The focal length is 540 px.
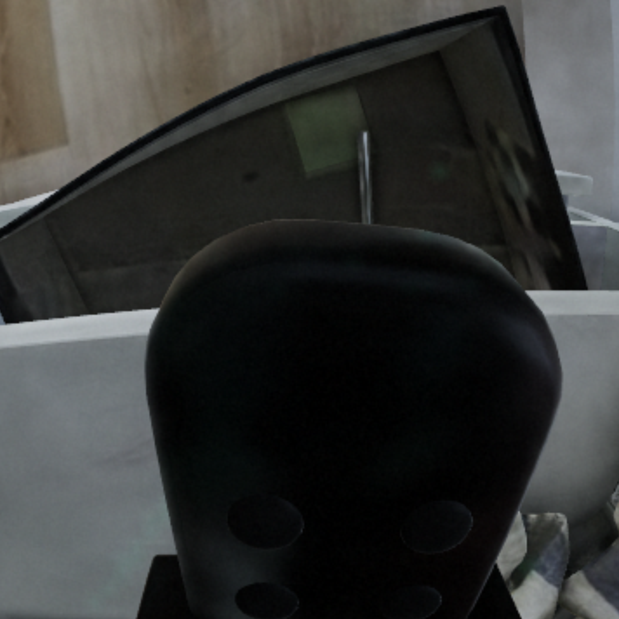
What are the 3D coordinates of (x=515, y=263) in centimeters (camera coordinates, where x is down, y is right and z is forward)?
(-3.6, 14.7, 37.0)

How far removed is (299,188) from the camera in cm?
35.7

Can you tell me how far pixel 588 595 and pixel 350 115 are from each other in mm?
305

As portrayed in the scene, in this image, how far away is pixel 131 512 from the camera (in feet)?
0.67

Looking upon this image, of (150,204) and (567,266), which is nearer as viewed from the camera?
(567,266)

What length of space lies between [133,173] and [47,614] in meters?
0.28

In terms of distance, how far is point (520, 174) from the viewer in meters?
0.30

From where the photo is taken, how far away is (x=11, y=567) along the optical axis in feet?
0.70

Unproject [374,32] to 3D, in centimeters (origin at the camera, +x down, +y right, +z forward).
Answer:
(-38.8, 9.2, 68.8)

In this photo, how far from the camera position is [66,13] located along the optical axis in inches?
25.89

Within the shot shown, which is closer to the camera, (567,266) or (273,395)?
(273,395)

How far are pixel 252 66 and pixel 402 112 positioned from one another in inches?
16.93

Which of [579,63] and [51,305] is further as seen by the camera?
[579,63]

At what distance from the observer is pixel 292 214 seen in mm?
361

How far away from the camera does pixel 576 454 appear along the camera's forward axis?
0.653 feet

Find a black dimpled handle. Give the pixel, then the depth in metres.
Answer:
(326, 527), 0.048 metres

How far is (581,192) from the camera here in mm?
394

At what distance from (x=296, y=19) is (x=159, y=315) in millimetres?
755
